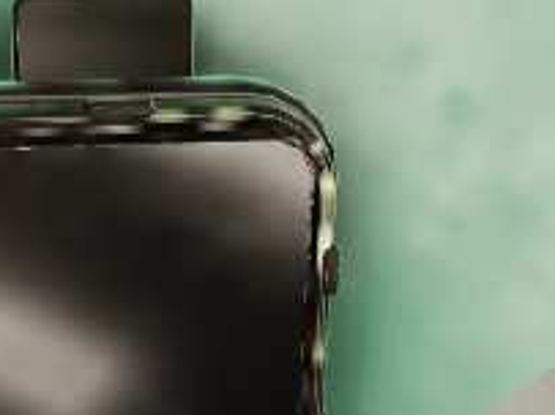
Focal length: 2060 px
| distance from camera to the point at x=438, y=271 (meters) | 0.17 |
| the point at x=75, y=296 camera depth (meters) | 0.15 |
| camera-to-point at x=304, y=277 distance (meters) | 0.16 |
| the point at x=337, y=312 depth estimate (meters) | 0.17 |
